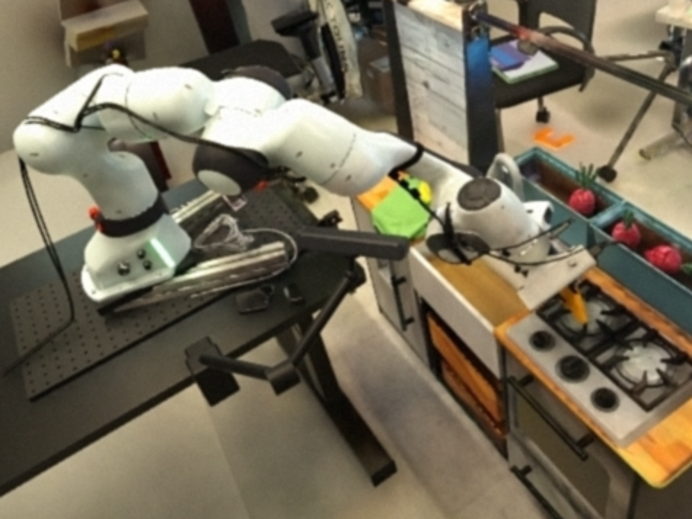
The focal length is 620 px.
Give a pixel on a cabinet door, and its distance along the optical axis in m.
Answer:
(388,276), 1.783 m

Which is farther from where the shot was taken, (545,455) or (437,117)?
(437,117)

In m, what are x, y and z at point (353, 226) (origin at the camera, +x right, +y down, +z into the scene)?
(0.032, -0.135, 2.473)

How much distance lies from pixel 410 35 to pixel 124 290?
2.894ft

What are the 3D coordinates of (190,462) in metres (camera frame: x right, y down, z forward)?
(-0.442, 0.574, 1.875)

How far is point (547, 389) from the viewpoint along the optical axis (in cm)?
120.0

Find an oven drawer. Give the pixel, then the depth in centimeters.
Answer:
(541, 483), 145.7 centimeters

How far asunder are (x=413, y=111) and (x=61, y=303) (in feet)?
3.222

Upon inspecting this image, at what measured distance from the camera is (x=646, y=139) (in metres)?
2.484

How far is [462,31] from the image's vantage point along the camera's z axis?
123.0 cm

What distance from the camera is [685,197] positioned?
219.9cm

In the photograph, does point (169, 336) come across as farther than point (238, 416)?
No

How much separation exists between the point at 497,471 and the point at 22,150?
132.3cm

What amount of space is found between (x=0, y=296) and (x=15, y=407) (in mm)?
347

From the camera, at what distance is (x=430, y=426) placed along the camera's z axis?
178.4 cm

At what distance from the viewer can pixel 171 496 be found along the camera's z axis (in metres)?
1.814

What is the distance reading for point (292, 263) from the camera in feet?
4.330

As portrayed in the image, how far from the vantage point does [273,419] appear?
75.50 inches

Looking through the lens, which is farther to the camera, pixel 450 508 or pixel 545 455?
pixel 450 508
